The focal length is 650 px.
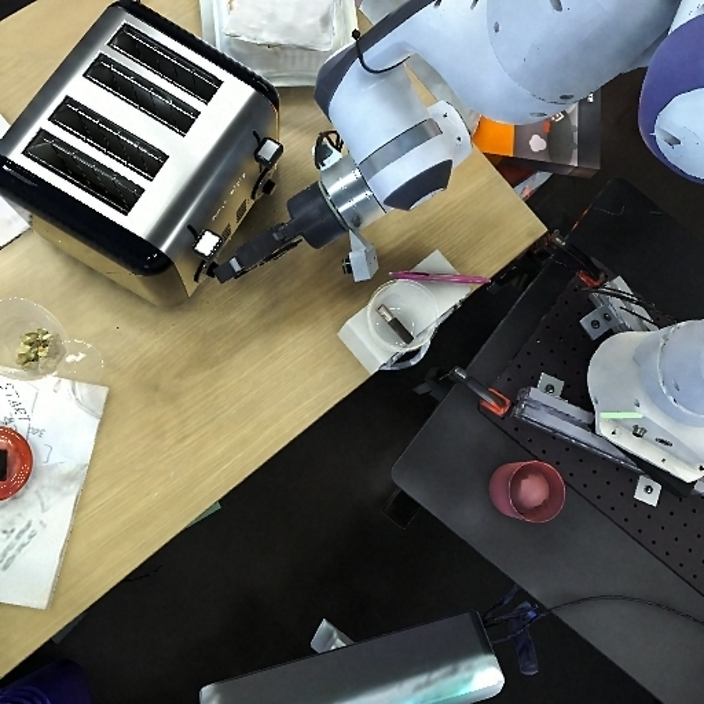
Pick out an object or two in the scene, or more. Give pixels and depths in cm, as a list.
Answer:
- red cup [503, 475]: 87.2 cm
- wine glass [74, 358]: 85.0 cm

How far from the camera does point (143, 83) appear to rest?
77.1cm

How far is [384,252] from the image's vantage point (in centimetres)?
94.8

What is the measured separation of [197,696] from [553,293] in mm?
1208

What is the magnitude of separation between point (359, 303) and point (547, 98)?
494 mm

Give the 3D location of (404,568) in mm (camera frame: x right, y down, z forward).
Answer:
(131, 535, 1598)

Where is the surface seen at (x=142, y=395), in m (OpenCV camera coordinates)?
(-0.280, 0.058, 0.864)

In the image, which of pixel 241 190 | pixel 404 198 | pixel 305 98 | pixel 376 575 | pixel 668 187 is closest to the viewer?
pixel 404 198

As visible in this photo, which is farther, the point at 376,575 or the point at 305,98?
the point at 376,575

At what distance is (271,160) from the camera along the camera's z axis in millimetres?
785

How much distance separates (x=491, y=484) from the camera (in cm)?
90.4

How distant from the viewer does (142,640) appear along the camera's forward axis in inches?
58.60

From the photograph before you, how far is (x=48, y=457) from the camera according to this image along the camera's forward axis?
0.832 m

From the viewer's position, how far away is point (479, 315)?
5.724ft

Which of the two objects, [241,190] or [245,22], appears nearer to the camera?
[241,190]

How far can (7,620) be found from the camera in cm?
79.4

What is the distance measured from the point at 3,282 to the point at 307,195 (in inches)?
16.90

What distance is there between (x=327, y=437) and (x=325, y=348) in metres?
0.754
